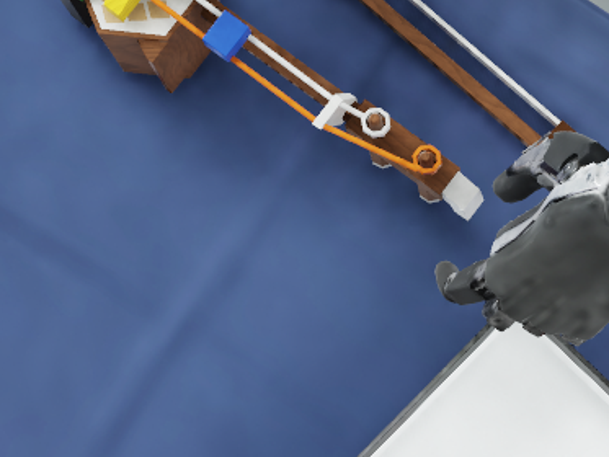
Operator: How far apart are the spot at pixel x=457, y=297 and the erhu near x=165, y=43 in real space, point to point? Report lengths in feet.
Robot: roughly 0.8 ft
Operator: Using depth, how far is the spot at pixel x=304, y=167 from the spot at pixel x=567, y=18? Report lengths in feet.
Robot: Looks like 0.6 ft.
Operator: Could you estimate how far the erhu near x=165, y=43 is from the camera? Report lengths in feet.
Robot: I'd estimate 4.3 ft.
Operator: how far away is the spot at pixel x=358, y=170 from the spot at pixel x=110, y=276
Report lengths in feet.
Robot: Around 0.5 ft, point to point.
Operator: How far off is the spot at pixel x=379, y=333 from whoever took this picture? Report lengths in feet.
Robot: Roughly 4.4 ft.
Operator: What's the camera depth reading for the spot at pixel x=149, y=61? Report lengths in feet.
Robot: Close to 4.3 ft.
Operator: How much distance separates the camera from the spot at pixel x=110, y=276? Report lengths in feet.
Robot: Its depth is about 4.5 ft.
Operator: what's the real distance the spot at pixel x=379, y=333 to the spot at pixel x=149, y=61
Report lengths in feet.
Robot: They're about 0.7 ft apart.
